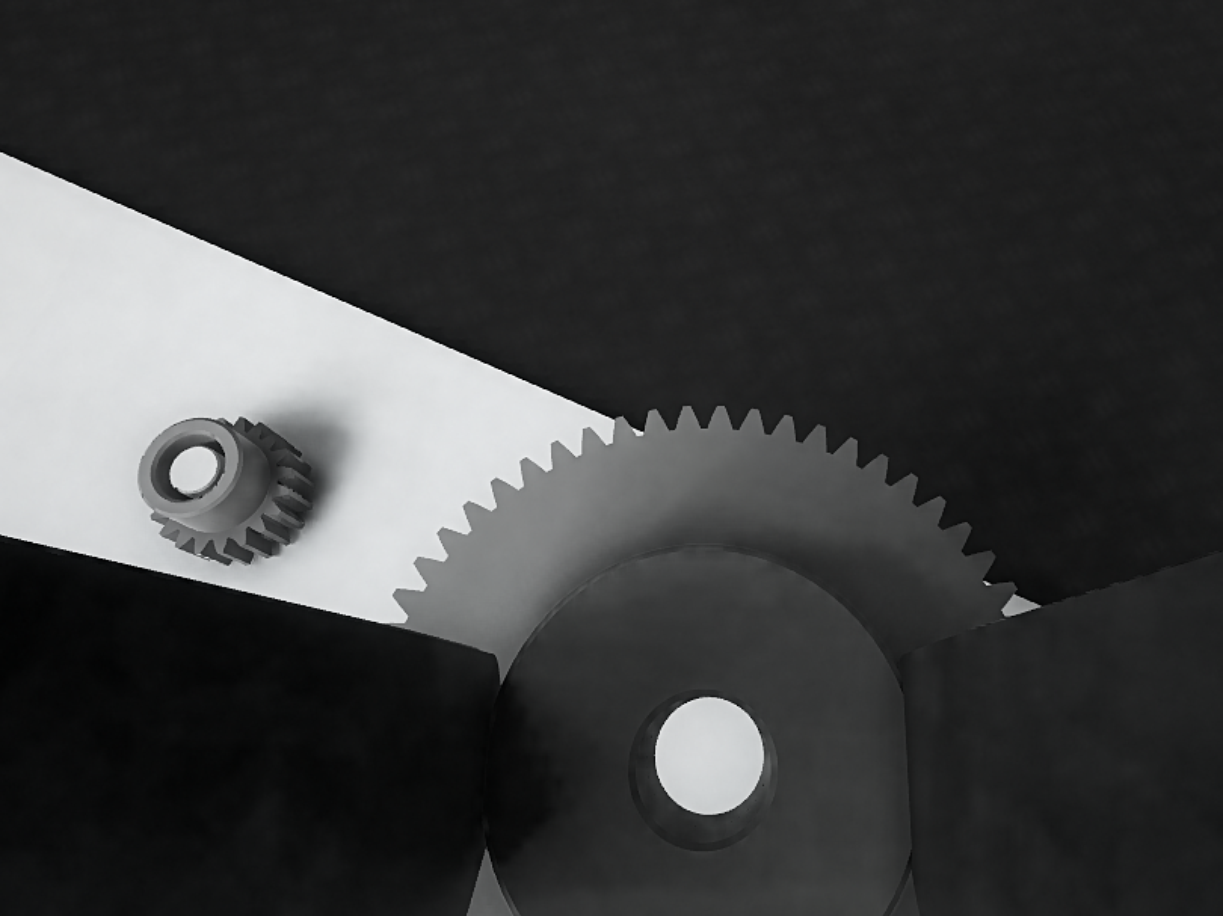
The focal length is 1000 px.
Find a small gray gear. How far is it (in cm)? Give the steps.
Position in the image: (272, 477)
Endpoints: (157, 436), (289, 539)
Size in pixels = √((289 - 157)² + (539 - 436)²) = 167 px
Actual size ≈ 2.7 cm
Depth = focal length × actual size / size in pixels = 1000 × 2.7 / 167 = 16.2 cm
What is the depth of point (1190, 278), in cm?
19.6
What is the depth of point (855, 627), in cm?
7.9
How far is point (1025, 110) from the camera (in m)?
0.211
